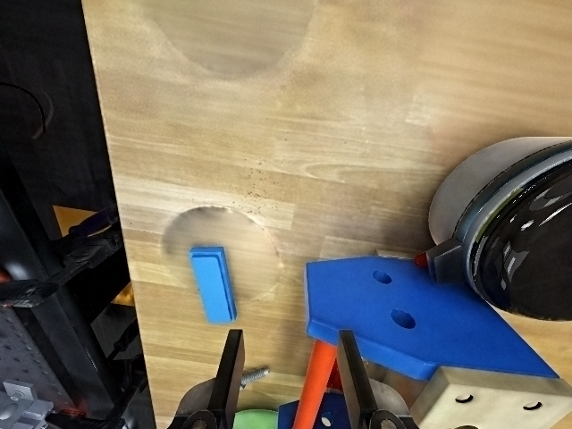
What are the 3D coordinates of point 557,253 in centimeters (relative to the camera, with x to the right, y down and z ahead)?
(15.1, 2.2, 12.7)

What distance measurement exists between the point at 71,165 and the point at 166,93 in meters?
1.179

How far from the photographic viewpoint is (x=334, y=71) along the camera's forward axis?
16.1 cm

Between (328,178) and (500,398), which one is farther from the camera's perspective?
(328,178)

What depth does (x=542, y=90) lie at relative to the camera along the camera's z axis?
161 mm

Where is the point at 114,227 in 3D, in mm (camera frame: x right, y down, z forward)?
(-397, 30, 530)

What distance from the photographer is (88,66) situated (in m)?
0.825

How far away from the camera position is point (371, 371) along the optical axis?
0.291 meters

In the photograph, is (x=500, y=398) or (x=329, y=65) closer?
(x=500, y=398)

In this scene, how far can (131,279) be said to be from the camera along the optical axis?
252 mm

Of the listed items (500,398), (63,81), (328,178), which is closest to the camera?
(500,398)

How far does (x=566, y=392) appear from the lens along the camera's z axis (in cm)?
11.8

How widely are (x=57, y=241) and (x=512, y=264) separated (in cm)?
45.8

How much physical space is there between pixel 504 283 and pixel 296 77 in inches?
7.52

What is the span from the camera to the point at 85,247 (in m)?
0.282

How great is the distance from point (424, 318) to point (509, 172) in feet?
0.342

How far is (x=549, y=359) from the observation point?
0.935ft
